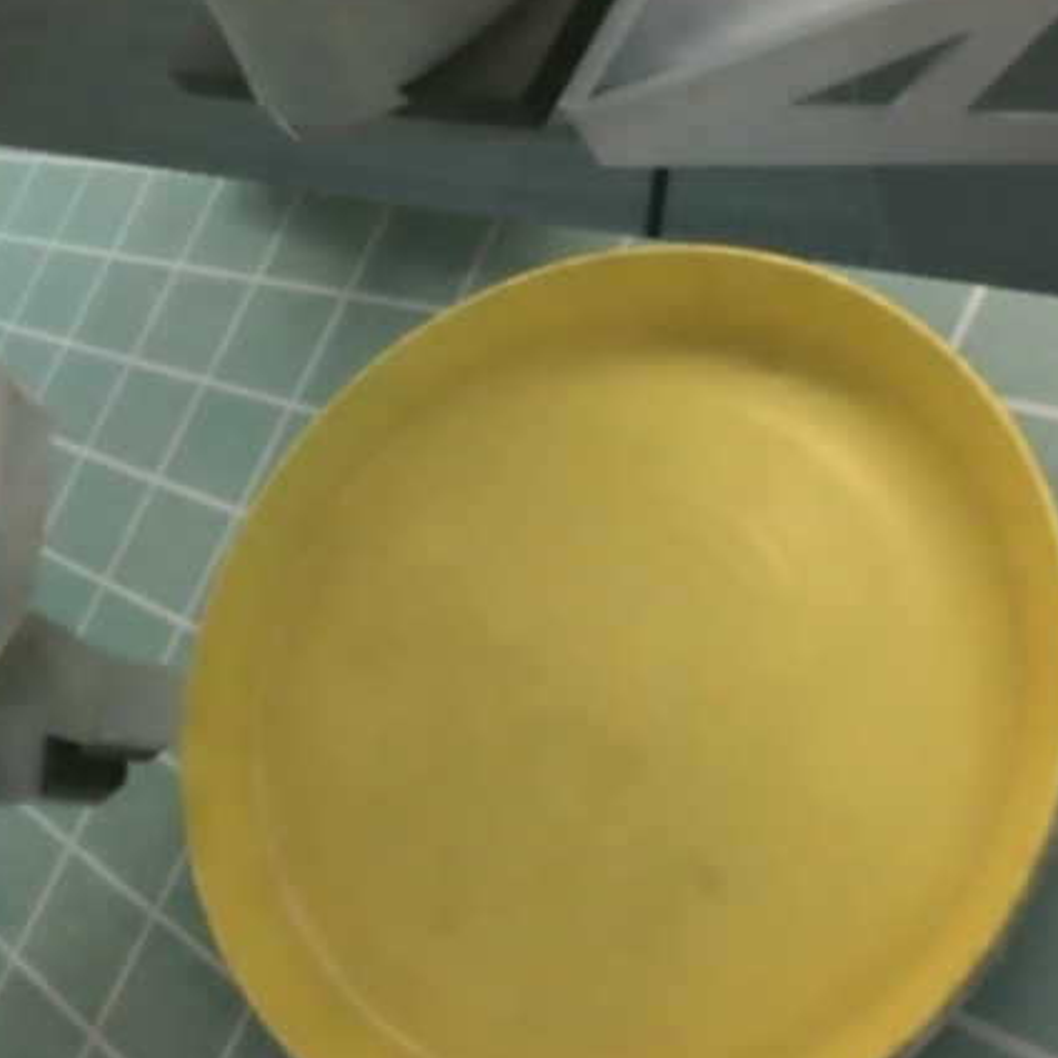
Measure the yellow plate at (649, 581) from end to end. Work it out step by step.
True size ~ 18.6 cm
Edge pixels: (289, 1052), (972, 369)
Size in pixels = sqrt((972 - 289)**2 + (1052 - 369)**2) = 966 px
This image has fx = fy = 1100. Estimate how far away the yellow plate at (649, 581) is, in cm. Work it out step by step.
Depth = focal length * true size / size in pixels = 1100 * 18.6 / 966 = 21.2 cm
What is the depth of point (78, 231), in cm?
47.6
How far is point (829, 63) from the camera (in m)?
0.349
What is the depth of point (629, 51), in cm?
34.9
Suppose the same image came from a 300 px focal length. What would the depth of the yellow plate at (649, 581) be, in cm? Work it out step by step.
Depth = focal length * true size / size in pixels = 300 * 18.6 / 966 = 5.8 cm
